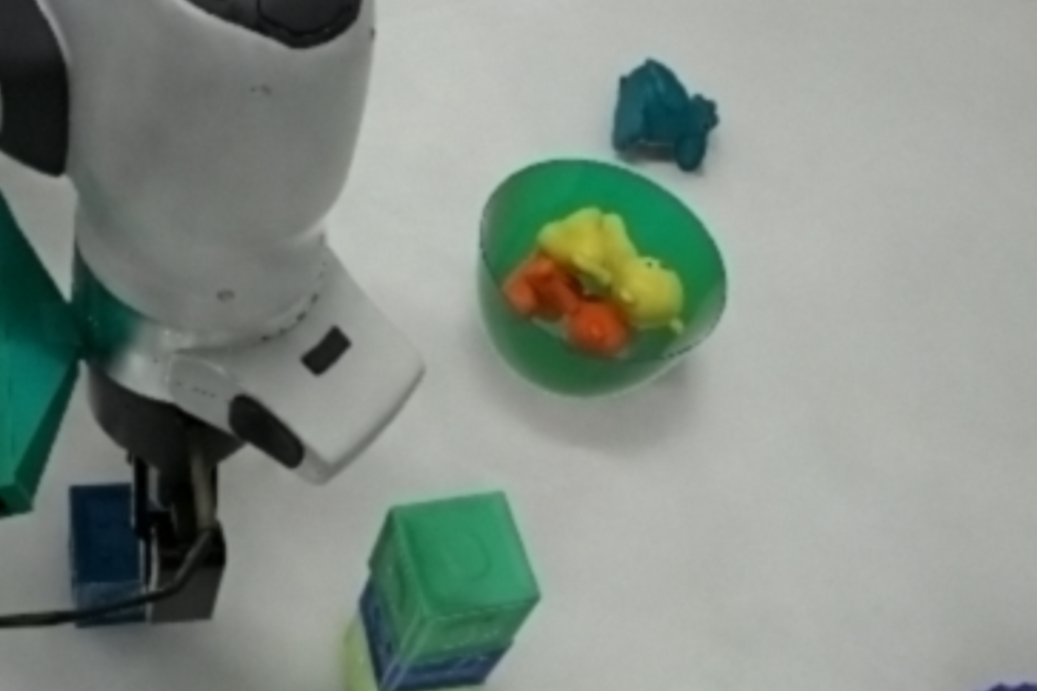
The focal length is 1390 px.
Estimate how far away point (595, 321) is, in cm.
83.2
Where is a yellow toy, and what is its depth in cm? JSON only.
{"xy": [578, 235], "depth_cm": 83.2}
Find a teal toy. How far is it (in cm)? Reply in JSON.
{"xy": [678, 124], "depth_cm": 96.2}
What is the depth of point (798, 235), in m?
0.978
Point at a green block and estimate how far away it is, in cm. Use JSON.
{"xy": [424, 595], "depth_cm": 57.4}
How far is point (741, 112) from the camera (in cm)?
103.6
